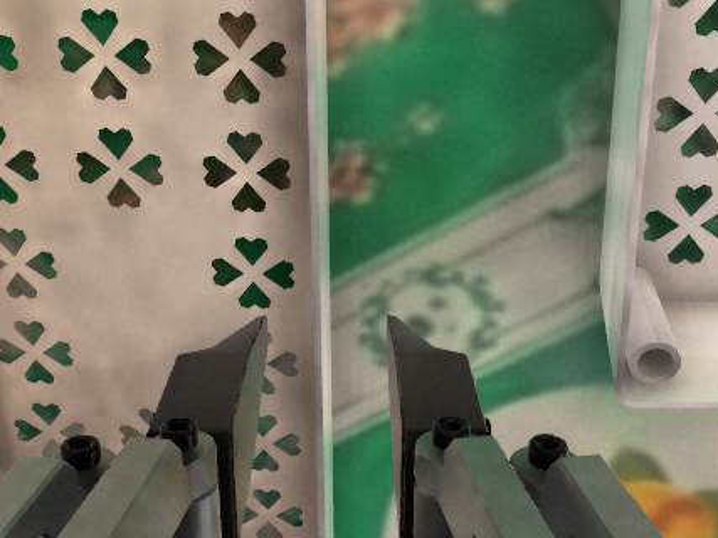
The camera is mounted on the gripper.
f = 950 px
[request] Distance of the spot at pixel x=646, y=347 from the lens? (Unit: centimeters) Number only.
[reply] 19.2
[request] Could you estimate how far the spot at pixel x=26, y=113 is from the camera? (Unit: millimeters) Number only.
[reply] 209
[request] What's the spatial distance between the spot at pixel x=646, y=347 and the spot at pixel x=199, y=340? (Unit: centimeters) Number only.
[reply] 10.8
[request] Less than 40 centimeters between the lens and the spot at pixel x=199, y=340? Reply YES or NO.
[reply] YES
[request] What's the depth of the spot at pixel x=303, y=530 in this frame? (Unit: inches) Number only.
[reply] 10.5
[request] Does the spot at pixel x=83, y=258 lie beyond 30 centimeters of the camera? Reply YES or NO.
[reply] NO
